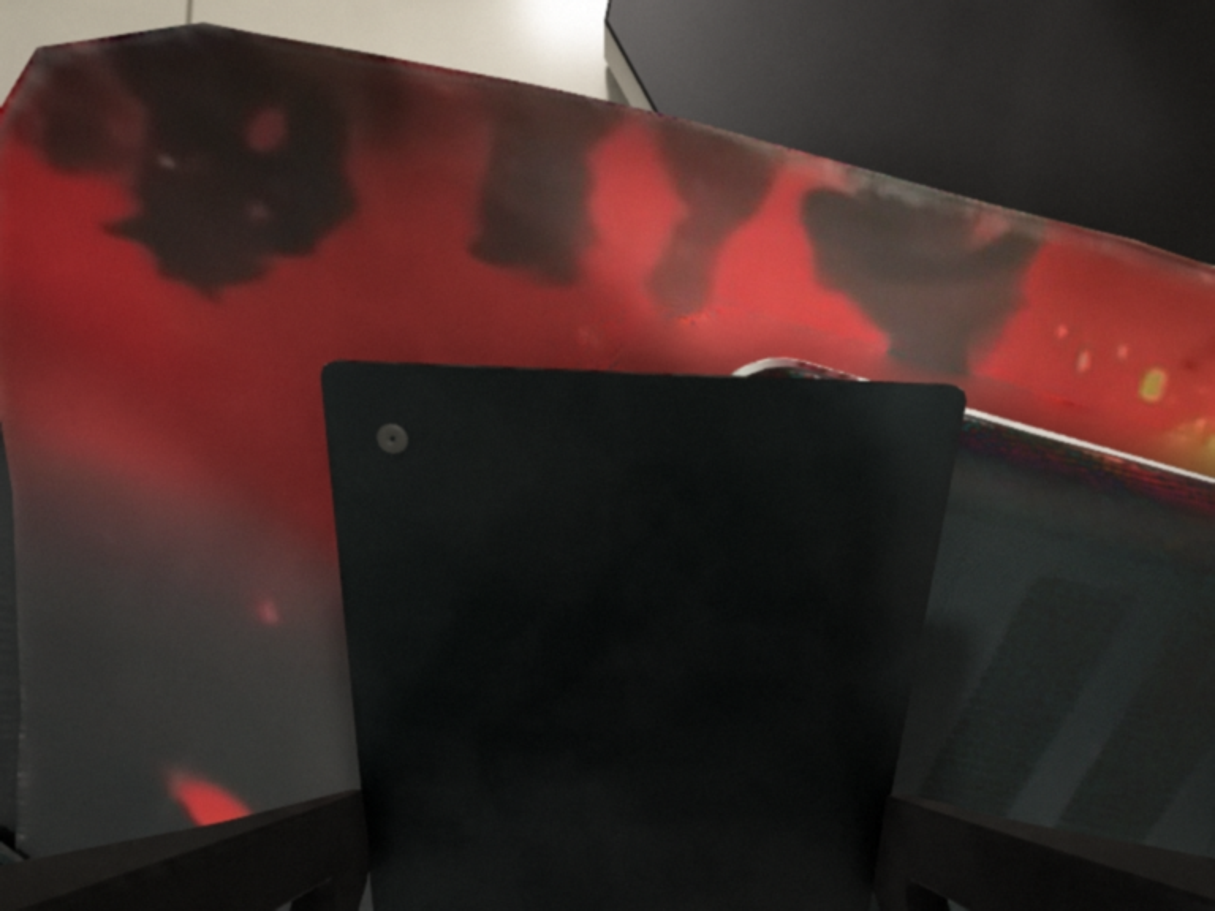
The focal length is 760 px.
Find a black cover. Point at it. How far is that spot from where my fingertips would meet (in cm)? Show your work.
Where the fingertips would meet: at (618, 832), depth: about 11.9 cm
Black cover: at (731, 687), depth: about 10.6 cm
Forward = object depth - fingertip depth = 10.6 - 11.9 = -1.3 cm
Right of the fingertips: about 1.6 cm
Down from the fingertips: about -2.7 cm
Straight-line distance = sqrt(forward^2 + right^2 + down^2) = sqrt((-1.3)^2 + 1.6^2 + (-2.7)^2) = 3.4 cm
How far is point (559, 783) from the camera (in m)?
0.114
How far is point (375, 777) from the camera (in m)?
0.115
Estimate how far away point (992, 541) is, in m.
0.138
